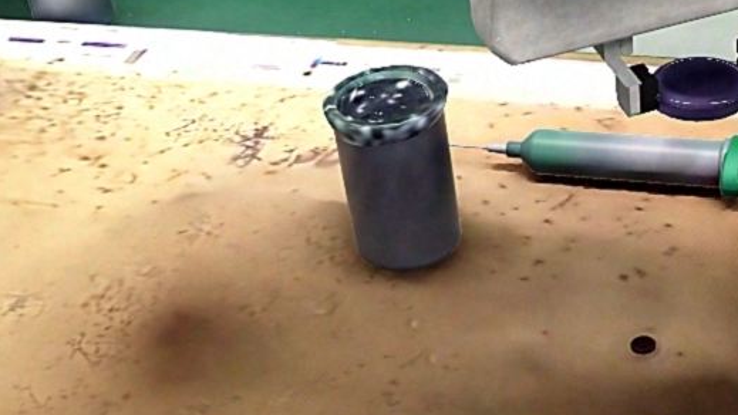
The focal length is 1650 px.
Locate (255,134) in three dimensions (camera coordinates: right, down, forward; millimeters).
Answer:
(-71, -46, 1043)

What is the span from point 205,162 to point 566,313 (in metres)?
0.28

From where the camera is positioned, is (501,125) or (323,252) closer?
(323,252)

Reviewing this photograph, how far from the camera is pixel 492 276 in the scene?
2.898ft

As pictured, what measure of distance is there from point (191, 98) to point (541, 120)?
0.24 meters

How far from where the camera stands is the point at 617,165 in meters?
0.92

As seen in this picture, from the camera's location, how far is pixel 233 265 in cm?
92.8

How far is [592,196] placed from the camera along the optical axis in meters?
0.93

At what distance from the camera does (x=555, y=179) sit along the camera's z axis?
95.1 cm

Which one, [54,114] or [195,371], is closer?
[195,371]

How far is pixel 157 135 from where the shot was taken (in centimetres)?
106.0

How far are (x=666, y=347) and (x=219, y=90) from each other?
1.325ft

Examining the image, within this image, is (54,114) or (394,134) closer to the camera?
(394,134)

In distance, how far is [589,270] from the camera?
874 mm

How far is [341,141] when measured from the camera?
2.834 ft

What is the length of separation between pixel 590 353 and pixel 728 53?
1.121 ft

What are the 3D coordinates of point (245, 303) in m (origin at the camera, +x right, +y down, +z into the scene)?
(-0.067, 0.052, 0.897)
